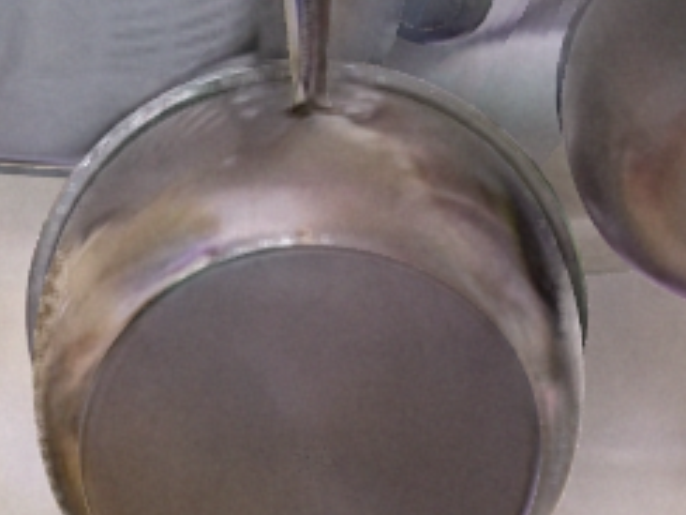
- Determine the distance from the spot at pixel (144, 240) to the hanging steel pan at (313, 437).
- ~6.9cm
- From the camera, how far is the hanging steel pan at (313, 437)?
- The depth is 65.3cm.
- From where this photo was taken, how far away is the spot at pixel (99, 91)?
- Somewhere near 70.8cm.
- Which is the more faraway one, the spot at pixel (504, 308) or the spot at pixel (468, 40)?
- the spot at pixel (468, 40)
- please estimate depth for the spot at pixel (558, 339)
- Its depth is about 65.9cm.
